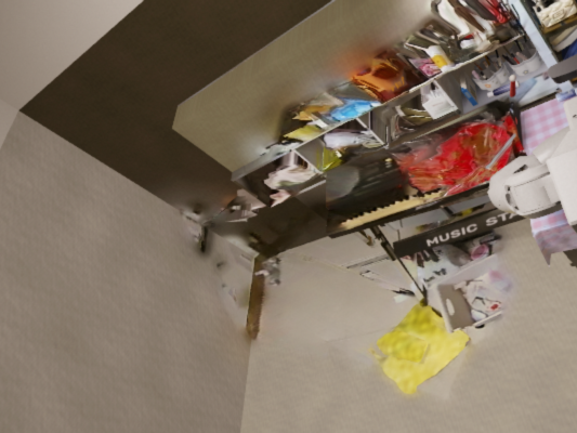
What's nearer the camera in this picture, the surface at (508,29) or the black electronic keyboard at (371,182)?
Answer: surface at (508,29)
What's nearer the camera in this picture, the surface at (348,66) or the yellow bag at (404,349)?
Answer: surface at (348,66)
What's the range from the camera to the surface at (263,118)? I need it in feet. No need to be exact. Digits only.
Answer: 9
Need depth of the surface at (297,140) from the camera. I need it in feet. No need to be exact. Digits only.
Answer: 9
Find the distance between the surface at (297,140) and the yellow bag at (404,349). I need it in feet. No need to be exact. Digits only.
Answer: 4
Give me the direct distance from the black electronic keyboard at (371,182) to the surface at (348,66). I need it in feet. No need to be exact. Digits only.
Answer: 2
